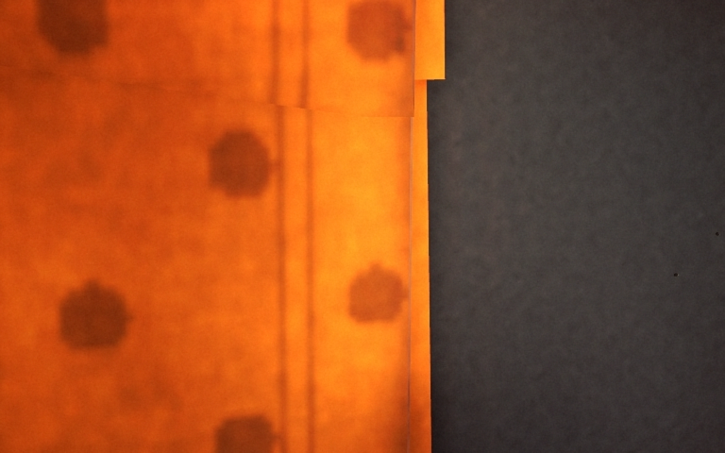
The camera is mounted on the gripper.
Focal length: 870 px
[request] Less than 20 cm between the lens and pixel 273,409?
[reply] Yes.
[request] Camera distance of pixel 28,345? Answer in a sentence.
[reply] It's 10.1 cm away.
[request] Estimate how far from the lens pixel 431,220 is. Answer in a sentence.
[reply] The depth is 13.0 cm.
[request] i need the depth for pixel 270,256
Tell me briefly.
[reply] Roughly 11.0 cm from the viewpoint.
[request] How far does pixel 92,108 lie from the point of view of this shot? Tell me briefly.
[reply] Roughly 10.0 cm.
